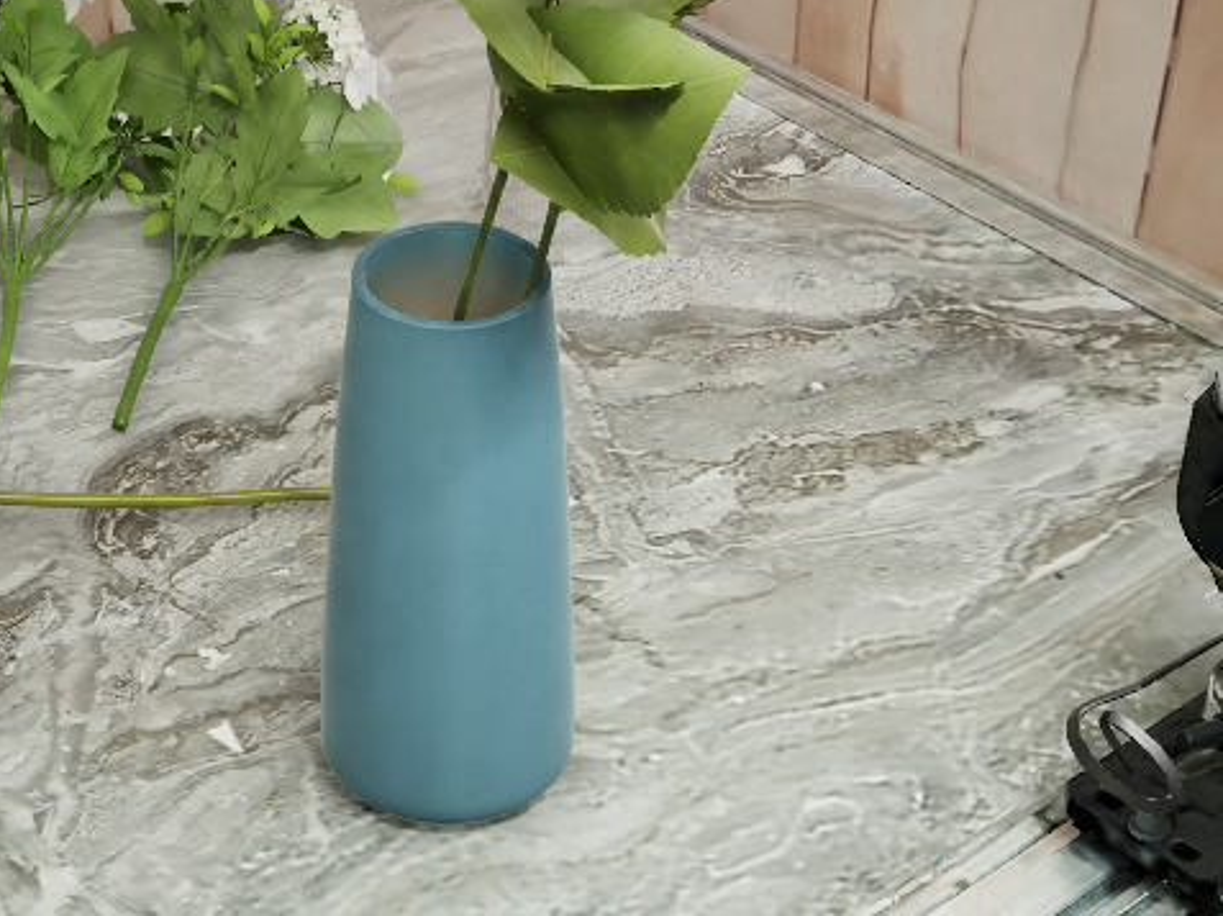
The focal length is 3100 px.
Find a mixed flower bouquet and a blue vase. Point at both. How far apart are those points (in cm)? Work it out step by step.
Mixed flower bouquet: at (278, 150), depth ≈ 144.4 cm
Blue vase: at (406, 545), depth ≈ 107.9 cm
Gap in the image plane ≈ 18.3 cm
Depth gap = 144.4 − 107.9 = 36.5 cm
Total distance = √(gap in the image plane² + depth gap²) = √(18.3² + 36.5²) = 40.8 cm
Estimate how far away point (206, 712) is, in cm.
120.6
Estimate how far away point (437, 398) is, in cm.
104.7
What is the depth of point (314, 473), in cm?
133.5
